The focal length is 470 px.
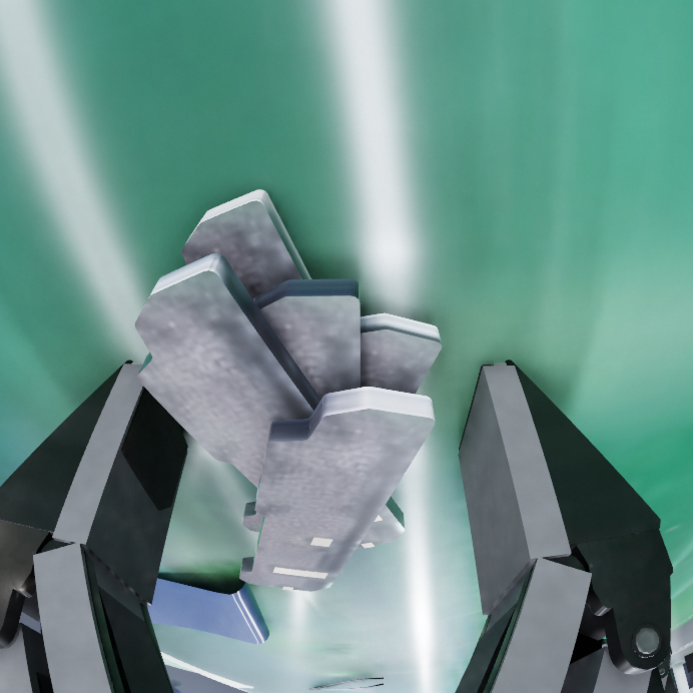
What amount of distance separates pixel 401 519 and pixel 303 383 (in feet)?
0.136

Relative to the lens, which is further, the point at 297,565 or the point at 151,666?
the point at 297,565

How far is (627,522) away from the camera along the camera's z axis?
56 mm

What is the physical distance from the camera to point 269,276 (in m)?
0.065

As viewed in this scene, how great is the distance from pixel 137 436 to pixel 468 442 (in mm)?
62

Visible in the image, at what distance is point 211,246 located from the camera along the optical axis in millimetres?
61

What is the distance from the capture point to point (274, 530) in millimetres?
79

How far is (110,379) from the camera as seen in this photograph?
7.8 cm

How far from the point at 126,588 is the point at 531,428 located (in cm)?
7.1

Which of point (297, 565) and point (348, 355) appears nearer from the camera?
point (348, 355)

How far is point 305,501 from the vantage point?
0.235 feet

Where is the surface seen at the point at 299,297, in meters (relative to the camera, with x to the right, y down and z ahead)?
(-0.006, -0.006, 0.056)

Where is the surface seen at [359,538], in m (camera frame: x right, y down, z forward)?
(0.002, 0.035, 0.081)

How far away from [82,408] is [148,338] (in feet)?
0.100

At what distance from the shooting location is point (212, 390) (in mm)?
61

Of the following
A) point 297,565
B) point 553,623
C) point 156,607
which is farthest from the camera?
point 156,607

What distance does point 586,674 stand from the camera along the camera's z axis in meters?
0.047

